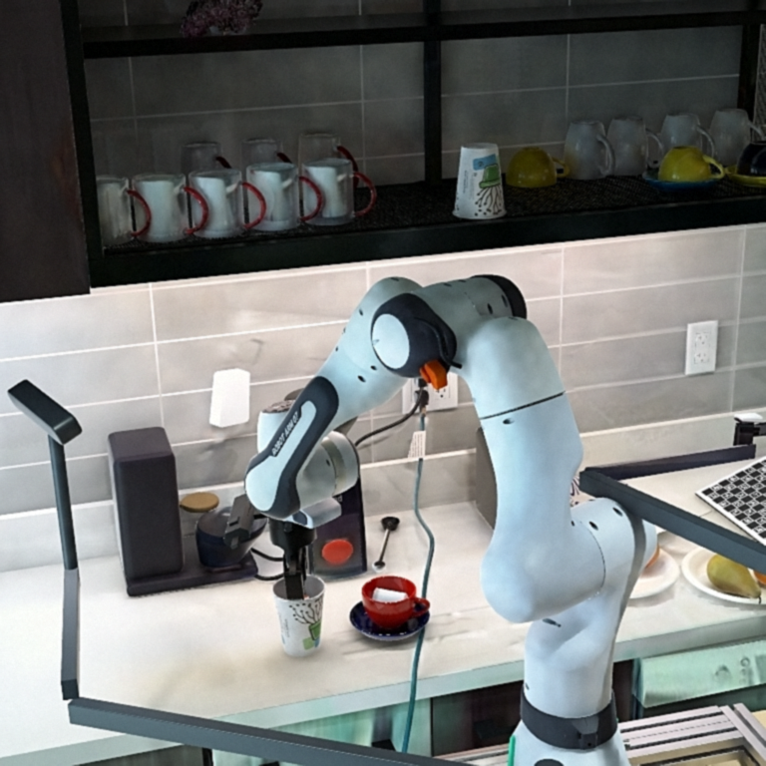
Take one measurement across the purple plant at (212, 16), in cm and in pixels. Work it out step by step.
True span: about 11.8 cm
Edge pixels: (182, 19), (260, 13)
Span in the image = sqrt((260 - 182)^2 + (19 - 13)^2) = 78 px
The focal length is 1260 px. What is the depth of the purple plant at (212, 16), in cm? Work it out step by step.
Distance = focal length * true span / span in the image = 1260 * 11.8 / 78 = 190.6 cm
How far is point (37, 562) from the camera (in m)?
2.359
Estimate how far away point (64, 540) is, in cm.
162.7
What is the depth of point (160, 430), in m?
2.297
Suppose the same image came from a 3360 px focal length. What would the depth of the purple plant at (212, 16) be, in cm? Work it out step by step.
Distance = focal length * true span / span in the image = 3360 * 11.8 / 78 = 508.3 cm
